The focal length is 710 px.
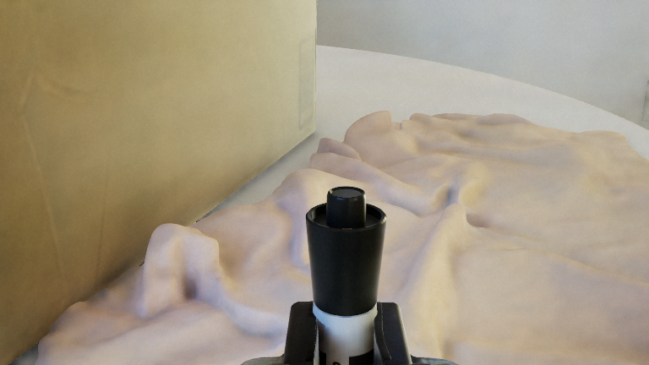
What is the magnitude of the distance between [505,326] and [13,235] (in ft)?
0.727

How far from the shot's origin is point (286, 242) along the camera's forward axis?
0.390m

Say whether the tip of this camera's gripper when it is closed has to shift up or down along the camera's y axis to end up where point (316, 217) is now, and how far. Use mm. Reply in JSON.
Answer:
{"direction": "up", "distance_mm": 32}

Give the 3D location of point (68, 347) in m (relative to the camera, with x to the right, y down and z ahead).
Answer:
(-0.112, 0.072, 0.309)

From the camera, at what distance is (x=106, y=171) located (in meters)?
0.357

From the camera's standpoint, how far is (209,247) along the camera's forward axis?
0.352 m

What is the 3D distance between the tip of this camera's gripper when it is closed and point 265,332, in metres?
0.136

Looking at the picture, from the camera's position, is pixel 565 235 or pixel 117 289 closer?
pixel 117 289

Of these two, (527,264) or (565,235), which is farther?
(565,235)

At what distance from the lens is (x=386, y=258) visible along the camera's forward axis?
1.214 ft

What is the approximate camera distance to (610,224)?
1.495 ft

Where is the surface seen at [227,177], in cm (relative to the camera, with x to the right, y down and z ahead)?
(-6.7, -0.4, 49.3)

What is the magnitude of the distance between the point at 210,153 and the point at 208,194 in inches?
1.09

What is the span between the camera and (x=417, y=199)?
1.492ft

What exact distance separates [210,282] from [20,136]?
111 millimetres

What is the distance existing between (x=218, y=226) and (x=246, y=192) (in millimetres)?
114

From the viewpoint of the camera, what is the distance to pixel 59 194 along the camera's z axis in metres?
0.323

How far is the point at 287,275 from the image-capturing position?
342 millimetres

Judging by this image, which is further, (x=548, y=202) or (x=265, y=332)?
(x=548, y=202)

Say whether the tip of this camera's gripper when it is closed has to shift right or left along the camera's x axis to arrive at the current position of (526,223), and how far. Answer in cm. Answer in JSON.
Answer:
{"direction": "right", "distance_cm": 12.0}

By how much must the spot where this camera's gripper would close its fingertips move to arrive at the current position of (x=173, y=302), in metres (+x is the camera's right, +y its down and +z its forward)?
(-0.078, 0.017, 0.153)

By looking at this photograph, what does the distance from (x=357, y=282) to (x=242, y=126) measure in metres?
0.352

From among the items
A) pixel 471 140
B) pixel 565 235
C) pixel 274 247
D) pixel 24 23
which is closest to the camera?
pixel 24 23

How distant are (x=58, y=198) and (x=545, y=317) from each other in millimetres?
234

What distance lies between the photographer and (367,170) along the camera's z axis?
1.604ft

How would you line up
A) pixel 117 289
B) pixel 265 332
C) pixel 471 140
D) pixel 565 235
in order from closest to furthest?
pixel 265 332, pixel 117 289, pixel 565 235, pixel 471 140

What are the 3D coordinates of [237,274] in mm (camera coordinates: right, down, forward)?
(-45, 47, 365)
